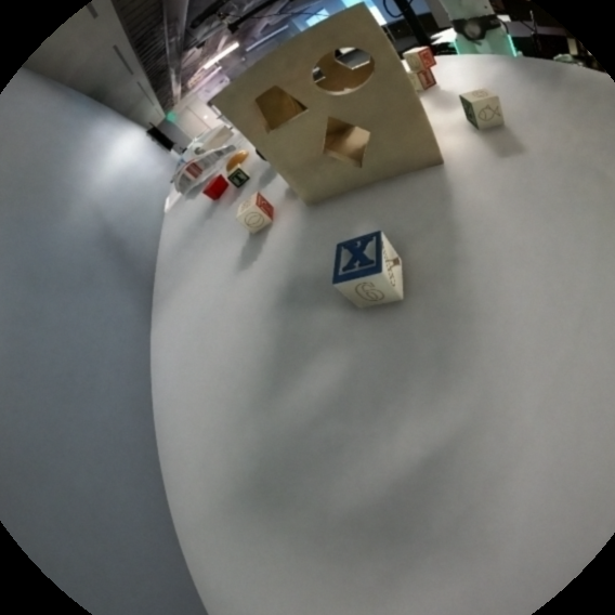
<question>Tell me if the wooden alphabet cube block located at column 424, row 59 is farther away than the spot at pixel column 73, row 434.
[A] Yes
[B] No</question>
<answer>A</answer>
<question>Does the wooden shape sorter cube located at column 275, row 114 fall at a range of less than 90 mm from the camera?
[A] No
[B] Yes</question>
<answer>A</answer>
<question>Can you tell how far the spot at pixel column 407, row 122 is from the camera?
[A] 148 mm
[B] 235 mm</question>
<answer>A</answer>
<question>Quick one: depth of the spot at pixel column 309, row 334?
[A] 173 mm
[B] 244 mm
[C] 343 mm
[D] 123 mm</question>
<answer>A</answer>
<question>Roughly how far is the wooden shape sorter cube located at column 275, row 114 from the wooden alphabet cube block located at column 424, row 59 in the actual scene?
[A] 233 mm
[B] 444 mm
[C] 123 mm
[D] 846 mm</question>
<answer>A</answer>
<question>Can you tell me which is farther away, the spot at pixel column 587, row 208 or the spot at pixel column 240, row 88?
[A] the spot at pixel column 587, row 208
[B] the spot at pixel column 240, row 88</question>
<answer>B</answer>
